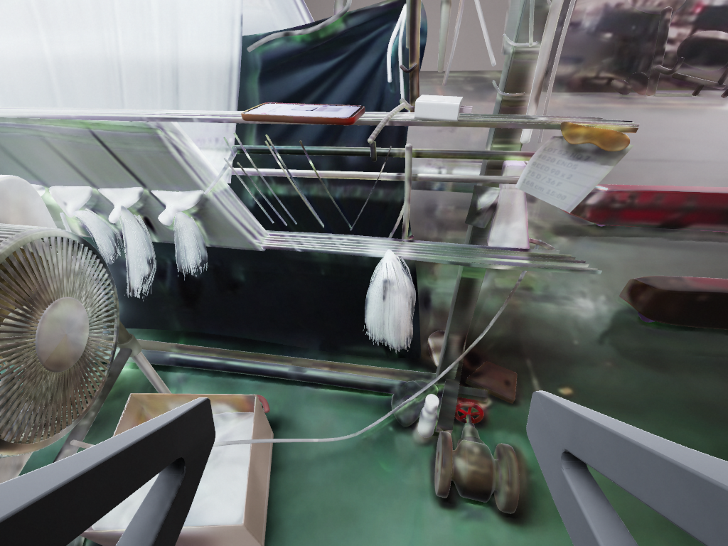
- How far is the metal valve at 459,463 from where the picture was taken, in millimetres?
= 826
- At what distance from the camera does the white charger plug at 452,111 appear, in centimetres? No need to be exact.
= 41
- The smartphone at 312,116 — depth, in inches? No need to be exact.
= 16
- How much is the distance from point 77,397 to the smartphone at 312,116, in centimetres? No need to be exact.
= 59
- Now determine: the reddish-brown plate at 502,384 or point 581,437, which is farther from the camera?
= reddish-brown plate at 502,384
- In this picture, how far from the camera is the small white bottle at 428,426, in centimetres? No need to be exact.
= 95
